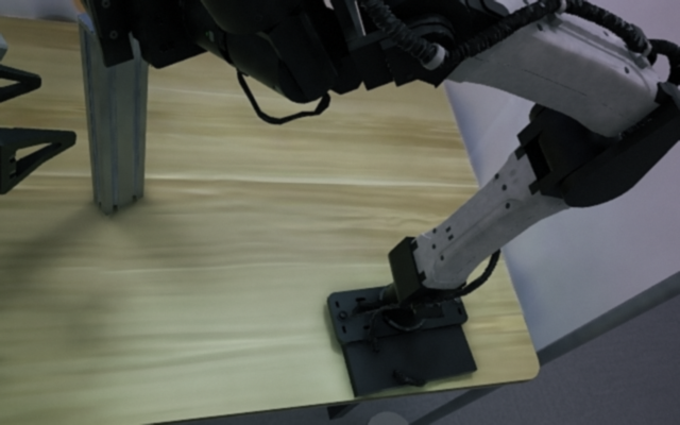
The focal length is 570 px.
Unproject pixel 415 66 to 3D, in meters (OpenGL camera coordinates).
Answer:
(0.041, 0.080, -0.309)

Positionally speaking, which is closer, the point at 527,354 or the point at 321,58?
the point at 321,58

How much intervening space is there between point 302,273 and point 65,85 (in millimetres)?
448

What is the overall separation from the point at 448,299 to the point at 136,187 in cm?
43.4

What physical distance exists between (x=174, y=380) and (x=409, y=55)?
515 millimetres

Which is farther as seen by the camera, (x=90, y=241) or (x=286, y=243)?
(x=286, y=243)

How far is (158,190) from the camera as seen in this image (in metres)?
0.792

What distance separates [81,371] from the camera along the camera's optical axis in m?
0.641

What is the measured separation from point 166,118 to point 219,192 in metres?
0.151

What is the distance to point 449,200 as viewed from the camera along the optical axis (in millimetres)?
948

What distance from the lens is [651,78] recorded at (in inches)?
15.99

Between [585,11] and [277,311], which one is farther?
[277,311]

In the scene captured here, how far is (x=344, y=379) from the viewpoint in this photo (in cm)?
72.9

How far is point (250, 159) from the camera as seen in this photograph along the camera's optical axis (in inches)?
34.16

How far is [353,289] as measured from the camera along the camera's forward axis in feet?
2.634

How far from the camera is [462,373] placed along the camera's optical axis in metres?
0.773

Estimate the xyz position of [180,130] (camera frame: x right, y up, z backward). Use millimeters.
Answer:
(-242, 124, -857)

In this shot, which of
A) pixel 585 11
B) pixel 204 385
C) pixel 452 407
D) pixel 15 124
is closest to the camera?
pixel 585 11

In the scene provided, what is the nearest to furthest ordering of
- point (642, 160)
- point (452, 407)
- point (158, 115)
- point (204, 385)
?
point (642, 160) < point (204, 385) < point (158, 115) < point (452, 407)

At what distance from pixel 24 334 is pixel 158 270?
16.4cm

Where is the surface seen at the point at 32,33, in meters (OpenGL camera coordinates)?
(-0.471, 0.274, -0.869)

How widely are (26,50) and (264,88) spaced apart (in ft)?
1.179

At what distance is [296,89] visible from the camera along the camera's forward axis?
332 millimetres
